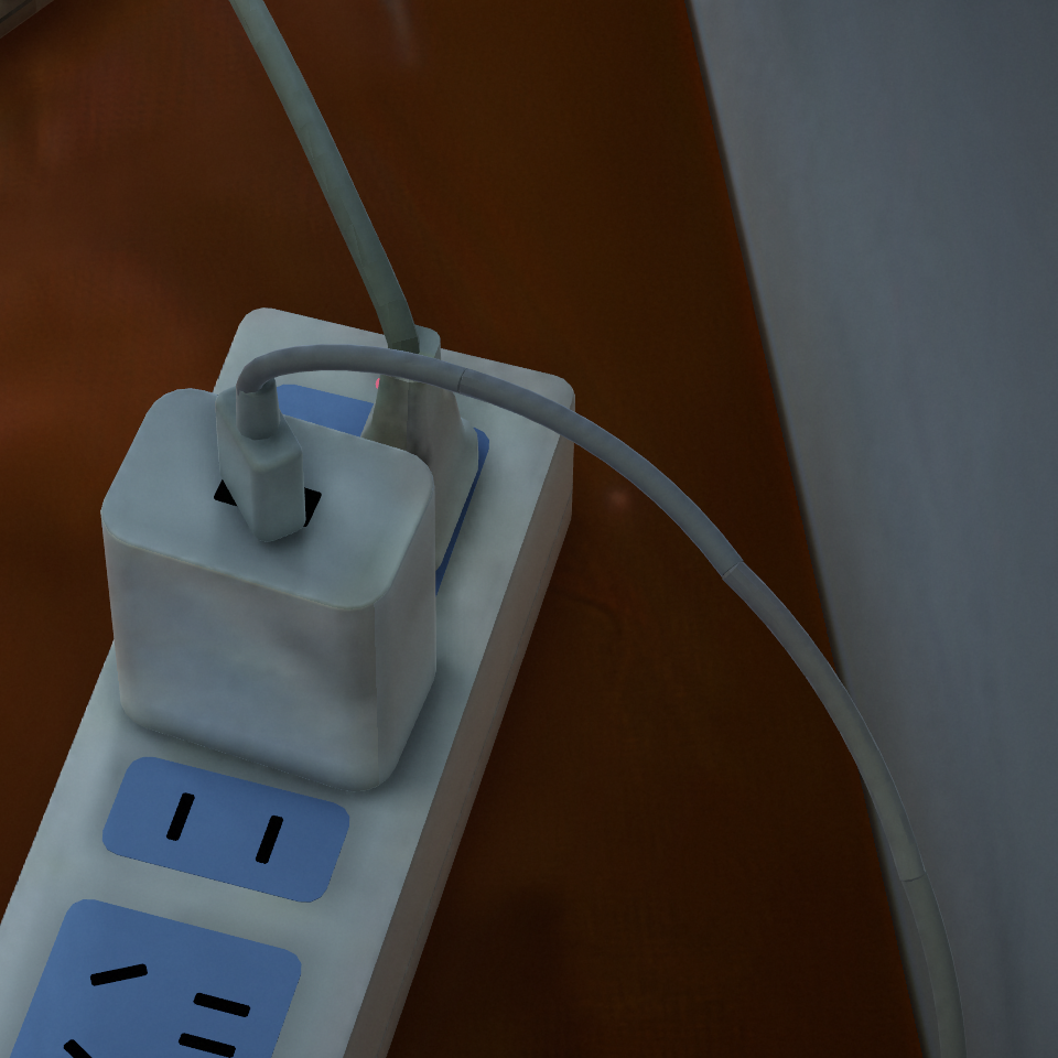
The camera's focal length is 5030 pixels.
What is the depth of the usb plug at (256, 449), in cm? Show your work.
Physical size ≈ 2.1 cm
Opposite edges: (232, 387), (289, 534)
Size in pixels = √((289 − 232)² + (534 − 387)²) = 158 px
Distance = focal length × physical size ÷ size in pixels = 5030 × 2.1 ÷ 158 = 66.9 cm
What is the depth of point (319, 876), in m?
0.680
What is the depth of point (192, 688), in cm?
67.9
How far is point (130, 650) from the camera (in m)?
0.678
